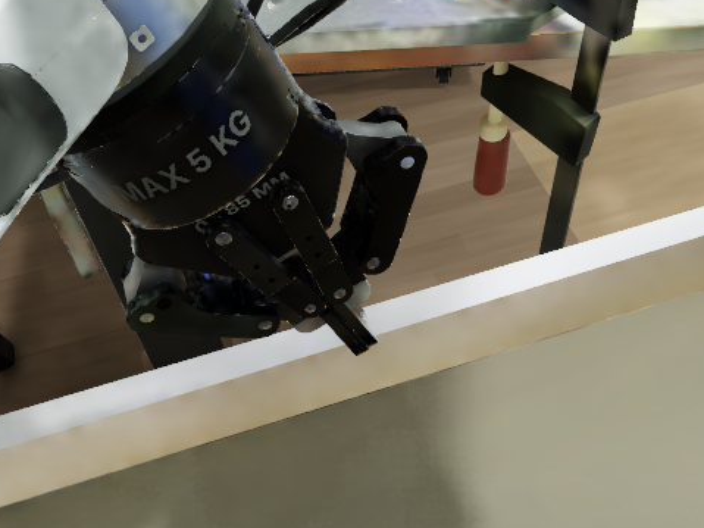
Report the point-to-point distance between the point at (159, 387) and the point at (149, 308).
[1] 5.0 centimeters
[2] 16.9 centimeters
[3] 7.5 centimeters
[4] 11.2 centimeters
4
If you measured straight from the point at (504, 508) to the point at (11, 275) with a ruler, what would you get?
[1] 223.4 centimeters
[2] 524.5 centimeters
[3] 342.3 centimeters
[4] 145.8 centimeters
4
From this vantage point, how far off is the point at (504, 508)?
[1] 30.9 centimeters
[2] 19.5 centimeters
1
Range to the point at (209, 511)?
[1] 31.4 centimeters
[2] 47.2 centimeters
[3] 106.7 centimeters
[4] 71.0 centimeters
1
Need to know the nearer one: the point at (159, 387) or the point at (149, 308).
[1] the point at (159, 387)
[2] the point at (149, 308)
2
Of the point at (11, 275) and the point at (205, 208), is the latter farther from the camera?
[1] No
[2] Yes
1
Tell me the distance from the viewpoint to the point at (512, 481).
[1] 17.1 centimeters
[2] 31.5 centimeters
2
